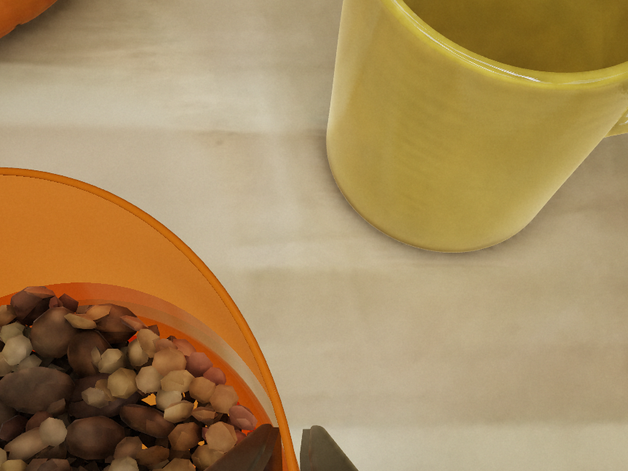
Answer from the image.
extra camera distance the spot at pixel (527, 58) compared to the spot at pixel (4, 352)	128 millimetres
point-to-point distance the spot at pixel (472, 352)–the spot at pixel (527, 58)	104 millimetres
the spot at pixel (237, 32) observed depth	295 millimetres
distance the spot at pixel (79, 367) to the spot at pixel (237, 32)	183 millimetres
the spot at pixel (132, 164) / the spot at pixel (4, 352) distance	133 millimetres
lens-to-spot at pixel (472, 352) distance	249 millimetres
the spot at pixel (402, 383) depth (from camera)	243 millimetres
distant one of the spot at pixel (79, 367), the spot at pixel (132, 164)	The spot at pixel (132, 164)
